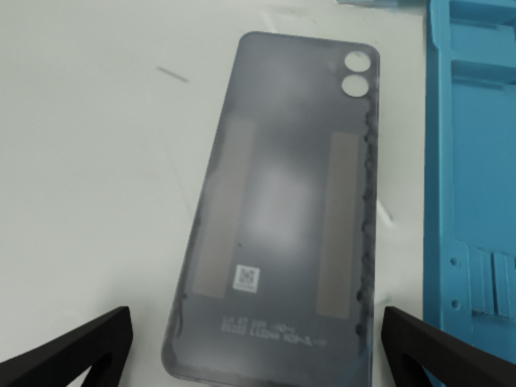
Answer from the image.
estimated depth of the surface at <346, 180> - 13.2 cm
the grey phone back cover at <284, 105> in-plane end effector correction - right: 1.3 cm, up: 7.2 cm
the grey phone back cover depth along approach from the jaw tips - 6.5 cm
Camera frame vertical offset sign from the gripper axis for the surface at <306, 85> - up
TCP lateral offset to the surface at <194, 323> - left: 2.4 cm
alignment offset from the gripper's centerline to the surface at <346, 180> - right: 3.9 cm, up: 4.1 cm
